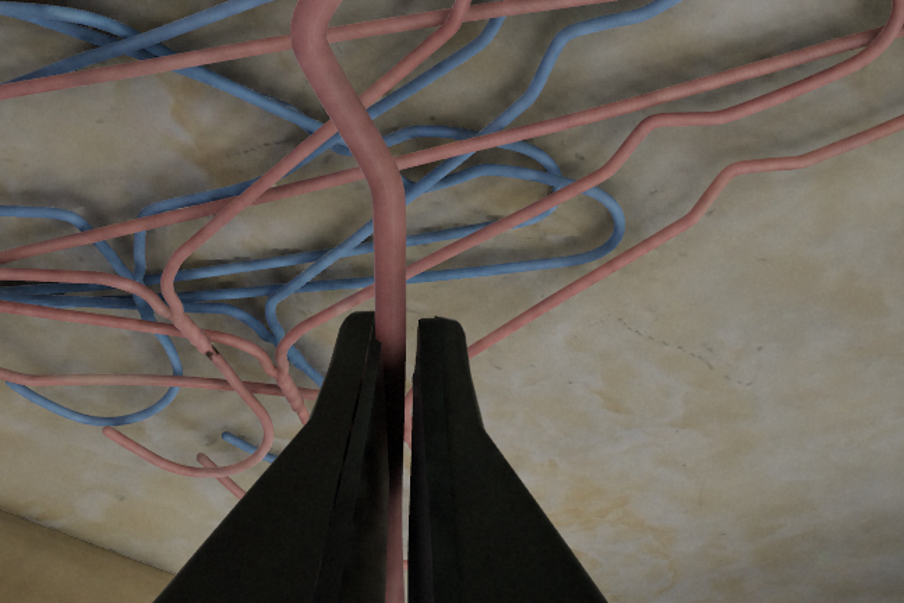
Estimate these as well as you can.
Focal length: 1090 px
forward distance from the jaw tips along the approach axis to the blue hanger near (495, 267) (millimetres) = 189
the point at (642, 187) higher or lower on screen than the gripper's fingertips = higher
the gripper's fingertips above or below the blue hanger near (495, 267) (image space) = below
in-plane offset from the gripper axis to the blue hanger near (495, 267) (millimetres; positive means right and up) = 27, -84
